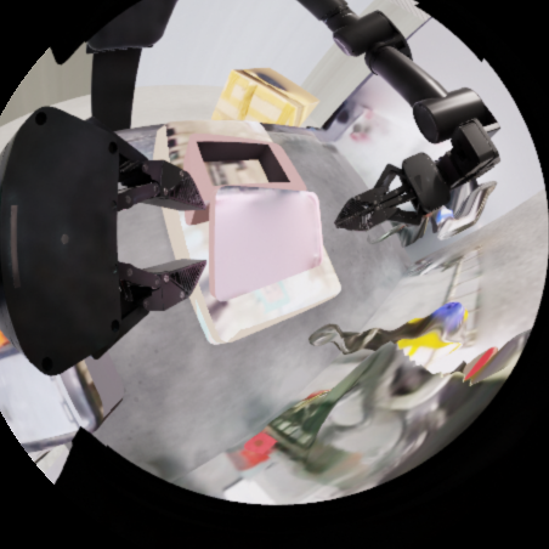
| point 339,475 vs point 250,159 nearer | point 339,475 |
| camera-to-point 202,123 distance | 11.9 inches |
| distance from camera to point 192,141 | 9.1 inches |
| est. distance point 165,306 to point 406,167 | 12.3 inches |
